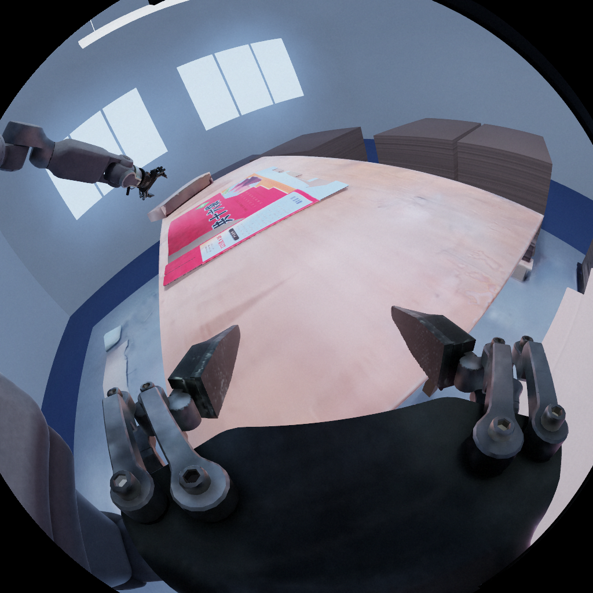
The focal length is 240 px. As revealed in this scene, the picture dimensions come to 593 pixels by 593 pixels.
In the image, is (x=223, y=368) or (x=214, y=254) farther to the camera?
(x=214, y=254)

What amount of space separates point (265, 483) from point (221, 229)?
0.527 m

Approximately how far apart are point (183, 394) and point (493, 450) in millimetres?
85

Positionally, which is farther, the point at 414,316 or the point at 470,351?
the point at 414,316

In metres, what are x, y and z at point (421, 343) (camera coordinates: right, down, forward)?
(0.053, 0.020, 0.090)

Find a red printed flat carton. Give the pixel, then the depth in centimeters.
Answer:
[241, 199], 59.2 centimeters

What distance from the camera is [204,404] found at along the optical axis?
2.98 inches

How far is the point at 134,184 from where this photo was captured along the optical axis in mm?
564

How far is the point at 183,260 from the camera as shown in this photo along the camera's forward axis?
0.441m

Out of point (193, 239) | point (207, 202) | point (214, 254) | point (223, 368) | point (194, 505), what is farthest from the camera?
point (207, 202)

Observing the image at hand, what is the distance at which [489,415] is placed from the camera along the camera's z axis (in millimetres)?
30

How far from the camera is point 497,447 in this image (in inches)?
0.92

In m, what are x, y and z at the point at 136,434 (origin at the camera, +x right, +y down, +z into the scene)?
(-0.057, 0.050, 0.062)

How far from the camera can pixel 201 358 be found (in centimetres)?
8.6

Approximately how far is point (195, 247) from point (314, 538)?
518 mm

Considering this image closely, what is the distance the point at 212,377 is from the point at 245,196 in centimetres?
60.7

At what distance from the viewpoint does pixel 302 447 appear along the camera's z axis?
0.042 m

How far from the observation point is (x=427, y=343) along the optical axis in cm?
8.5
